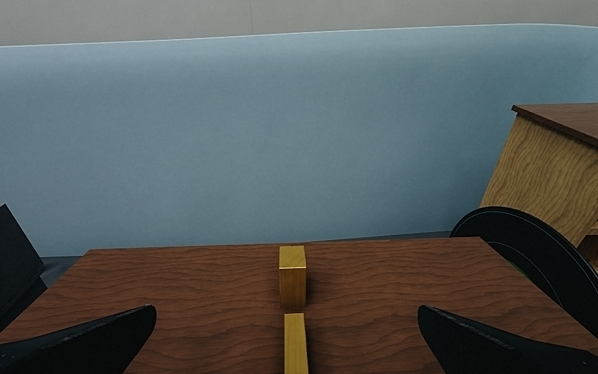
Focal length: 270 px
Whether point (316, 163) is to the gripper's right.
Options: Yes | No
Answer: Yes
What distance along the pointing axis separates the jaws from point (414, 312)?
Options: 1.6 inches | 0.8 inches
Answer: 1.6 inches
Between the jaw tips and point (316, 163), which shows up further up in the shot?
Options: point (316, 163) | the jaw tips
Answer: point (316, 163)
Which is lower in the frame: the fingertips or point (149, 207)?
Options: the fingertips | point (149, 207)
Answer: the fingertips
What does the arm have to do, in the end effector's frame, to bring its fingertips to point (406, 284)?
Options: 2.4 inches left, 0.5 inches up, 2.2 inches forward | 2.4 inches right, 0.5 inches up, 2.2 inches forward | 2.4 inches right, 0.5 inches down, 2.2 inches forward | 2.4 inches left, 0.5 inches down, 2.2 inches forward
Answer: 2.4 inches right, 0.5 inches down, 2.2 inches forward
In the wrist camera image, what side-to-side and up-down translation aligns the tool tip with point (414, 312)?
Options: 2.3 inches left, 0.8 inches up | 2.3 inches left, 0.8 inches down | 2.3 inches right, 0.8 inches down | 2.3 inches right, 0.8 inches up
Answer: 2.3 inches right, 0.8 inches down
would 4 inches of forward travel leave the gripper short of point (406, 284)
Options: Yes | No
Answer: No
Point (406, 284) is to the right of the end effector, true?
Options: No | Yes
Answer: Yes
